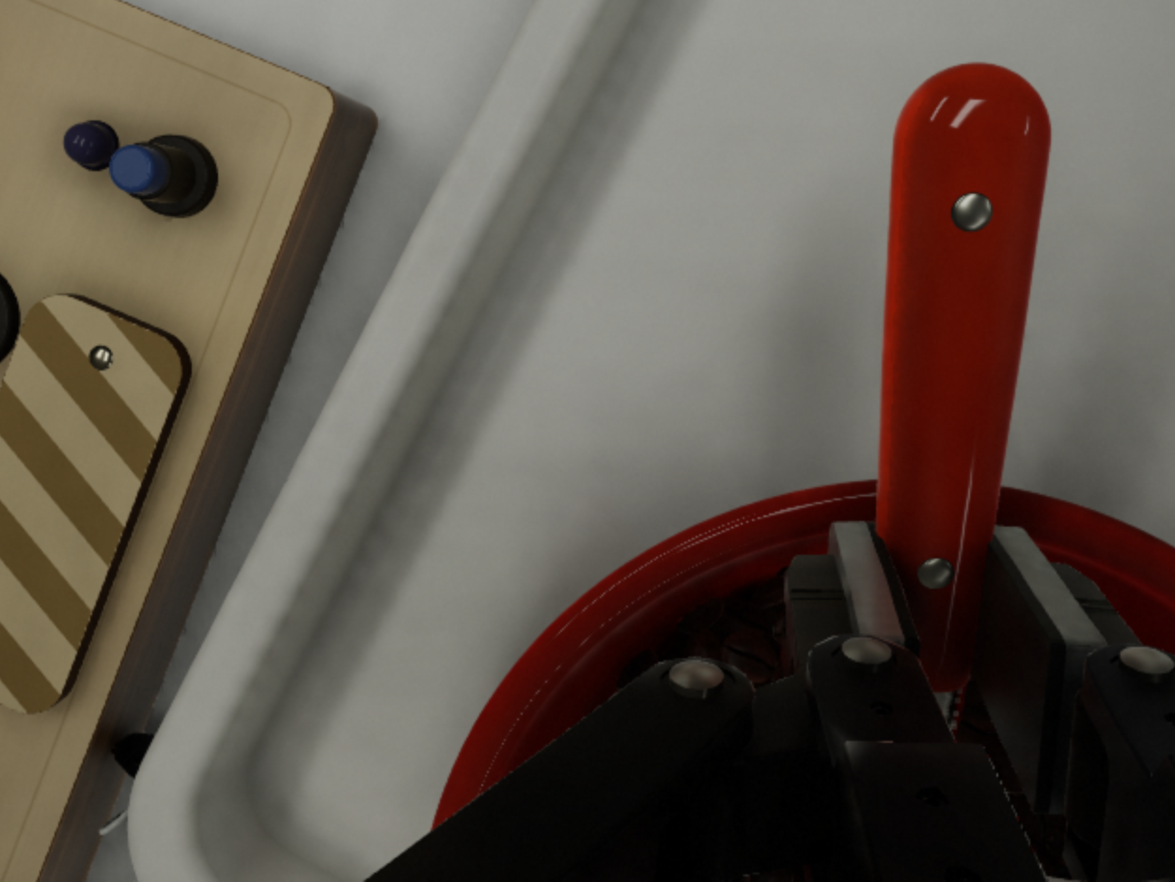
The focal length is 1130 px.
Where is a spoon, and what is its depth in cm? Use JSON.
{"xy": [971, 256], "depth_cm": 13.7}
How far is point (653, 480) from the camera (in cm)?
24.0
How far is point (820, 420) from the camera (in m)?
0.236
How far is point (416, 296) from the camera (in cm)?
21.3
